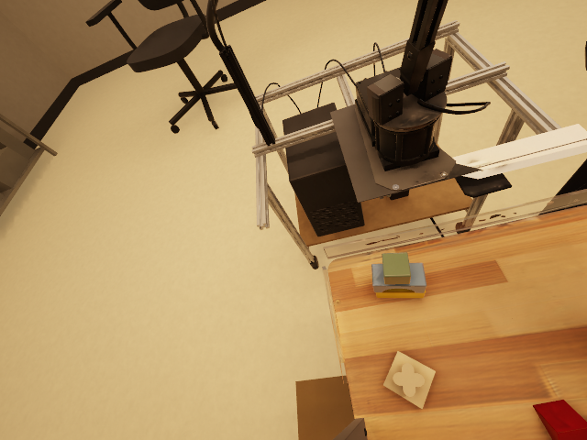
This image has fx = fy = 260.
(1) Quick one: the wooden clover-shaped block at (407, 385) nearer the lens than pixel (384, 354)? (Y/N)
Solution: Y.
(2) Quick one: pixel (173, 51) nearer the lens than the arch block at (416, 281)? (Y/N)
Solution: N.
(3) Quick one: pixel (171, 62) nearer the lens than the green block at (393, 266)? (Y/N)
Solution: N.
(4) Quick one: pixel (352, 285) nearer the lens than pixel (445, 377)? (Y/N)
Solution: N.
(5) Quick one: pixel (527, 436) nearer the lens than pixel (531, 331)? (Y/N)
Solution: Y.
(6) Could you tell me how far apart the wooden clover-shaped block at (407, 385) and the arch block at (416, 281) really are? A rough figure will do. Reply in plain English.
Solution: It's about 11 centimetres.
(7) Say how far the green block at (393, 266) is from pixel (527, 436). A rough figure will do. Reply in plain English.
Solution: The distance is about 20 centimetres.
